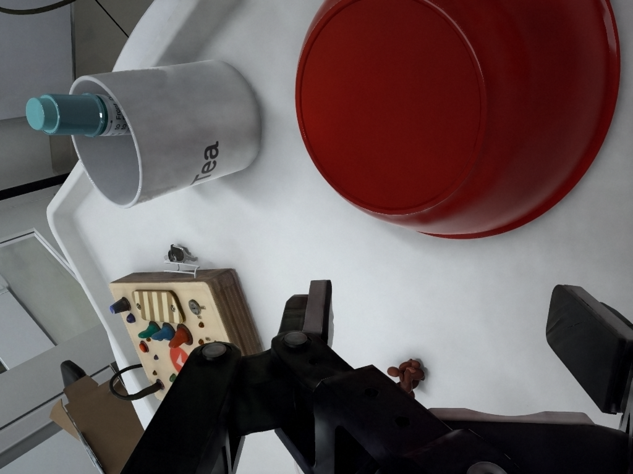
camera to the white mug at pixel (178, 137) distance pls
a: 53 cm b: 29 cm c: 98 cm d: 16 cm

b: 29 cm

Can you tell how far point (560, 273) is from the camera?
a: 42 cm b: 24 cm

b: 24 cm

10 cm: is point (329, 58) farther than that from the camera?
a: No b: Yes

b: Yes

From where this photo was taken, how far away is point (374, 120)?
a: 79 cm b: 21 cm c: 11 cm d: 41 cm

b: 21 cm

